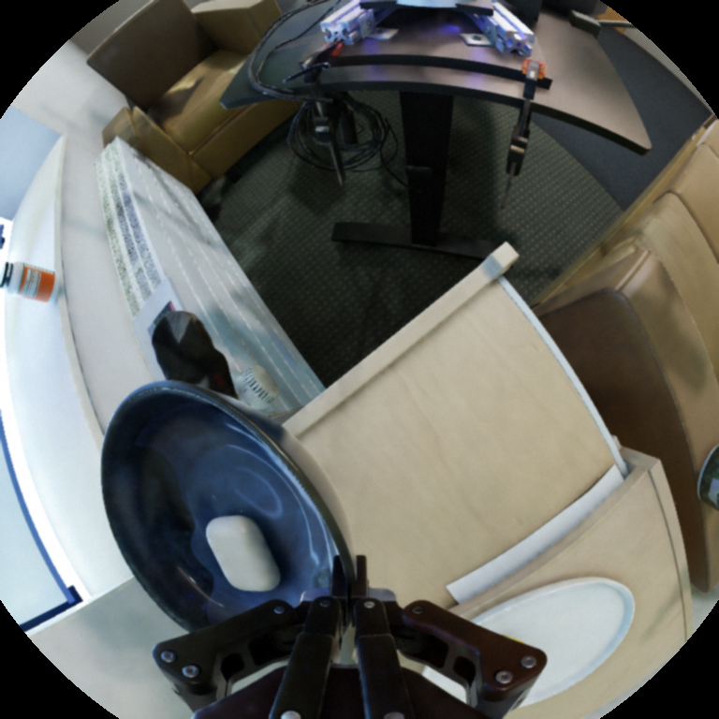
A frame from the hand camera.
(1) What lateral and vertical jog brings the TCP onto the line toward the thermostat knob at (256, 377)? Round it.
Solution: Left by 14 cm, then up by 10 cm.
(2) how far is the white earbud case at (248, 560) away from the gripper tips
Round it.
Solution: 7 cm.
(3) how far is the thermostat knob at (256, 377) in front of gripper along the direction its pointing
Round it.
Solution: 27 cm.
